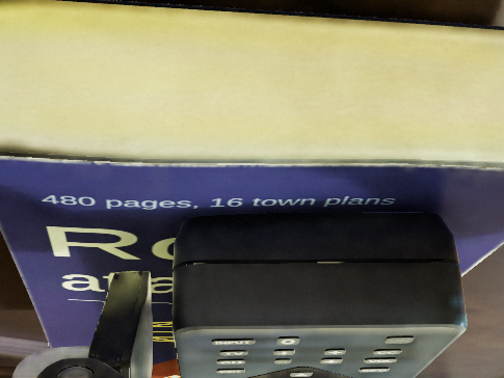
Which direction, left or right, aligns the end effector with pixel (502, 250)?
Right.
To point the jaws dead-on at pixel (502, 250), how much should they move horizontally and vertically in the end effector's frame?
66mm to the right, 25mm down.
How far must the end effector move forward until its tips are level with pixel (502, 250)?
Approximately 85mm.
